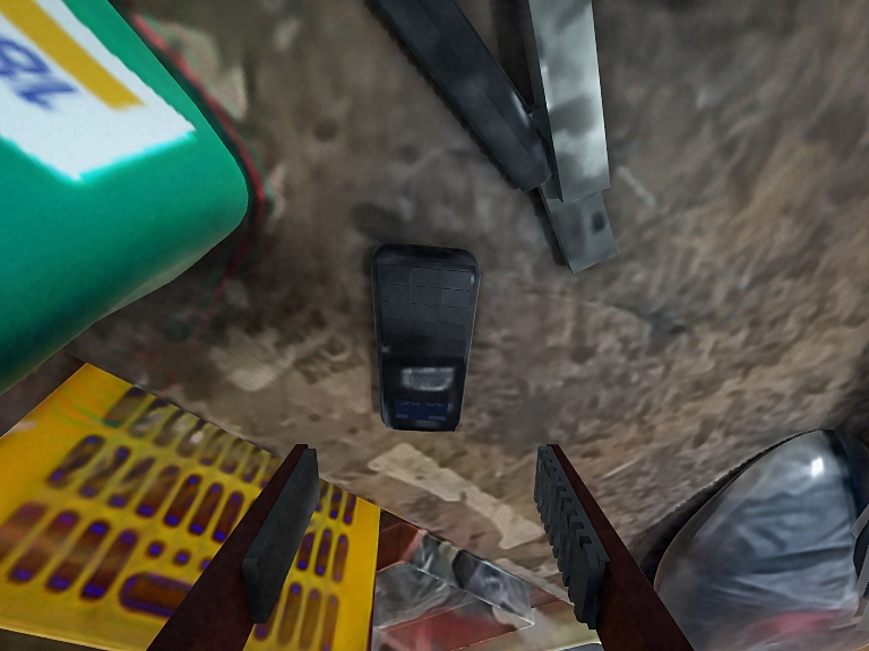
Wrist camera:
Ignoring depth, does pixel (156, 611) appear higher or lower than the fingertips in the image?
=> Lower
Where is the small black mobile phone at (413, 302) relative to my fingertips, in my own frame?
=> Left 0.7 cm; up 4.2 cm; forward 6.3 cm
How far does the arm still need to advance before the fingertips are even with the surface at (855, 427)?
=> 11.7 cm
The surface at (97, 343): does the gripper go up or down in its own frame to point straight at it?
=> Up
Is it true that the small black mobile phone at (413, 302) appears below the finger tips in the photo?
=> No
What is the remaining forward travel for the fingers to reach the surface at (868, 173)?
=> 6.2 cm
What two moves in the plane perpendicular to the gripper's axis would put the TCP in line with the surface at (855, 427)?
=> Right 28.6 cm; down 5.6 cm
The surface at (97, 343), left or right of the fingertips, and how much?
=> Left 17.4 cm
